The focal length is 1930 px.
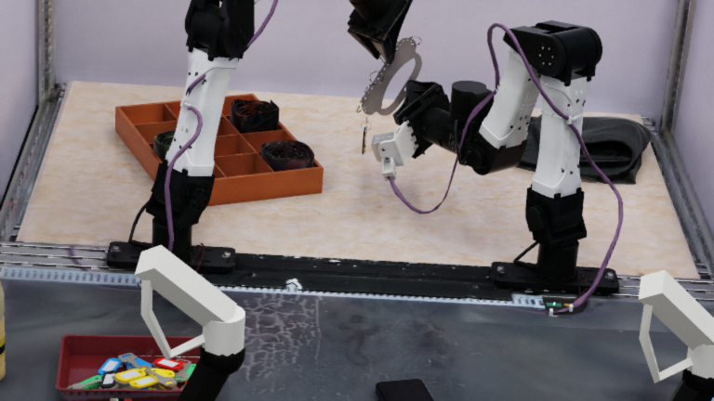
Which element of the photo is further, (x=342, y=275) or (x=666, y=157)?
(x=666, y=157)

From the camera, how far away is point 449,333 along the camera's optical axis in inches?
114.11

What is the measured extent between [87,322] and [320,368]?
14.16 inches

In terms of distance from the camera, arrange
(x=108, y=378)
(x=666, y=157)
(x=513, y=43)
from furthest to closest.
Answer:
(x=666, y=157), (x=513, y=43), (x=108, y=378)

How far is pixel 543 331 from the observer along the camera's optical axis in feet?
9.590

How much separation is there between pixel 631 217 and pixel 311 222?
1.835ft

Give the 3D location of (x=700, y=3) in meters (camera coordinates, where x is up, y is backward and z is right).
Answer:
(0.374, -3.641, 0.650)

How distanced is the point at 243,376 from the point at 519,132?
2.099ft

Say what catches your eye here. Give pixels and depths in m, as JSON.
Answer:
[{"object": "grey metal plate", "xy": [375, 100], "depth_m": 3.269}, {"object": "dark coil", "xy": [257, 120], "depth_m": 3.412}]

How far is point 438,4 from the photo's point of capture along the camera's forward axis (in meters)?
3.709

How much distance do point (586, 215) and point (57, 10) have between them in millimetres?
1117

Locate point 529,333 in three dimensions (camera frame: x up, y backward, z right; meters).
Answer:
(-0.202, -2.915, 0.261)

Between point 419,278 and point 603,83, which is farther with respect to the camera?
point 603,83

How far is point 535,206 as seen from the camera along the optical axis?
3.006 metres

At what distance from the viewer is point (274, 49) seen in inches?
147.40

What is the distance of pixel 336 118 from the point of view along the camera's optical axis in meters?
3.635

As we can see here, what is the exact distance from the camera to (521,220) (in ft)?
10.770

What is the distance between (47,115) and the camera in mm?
3690
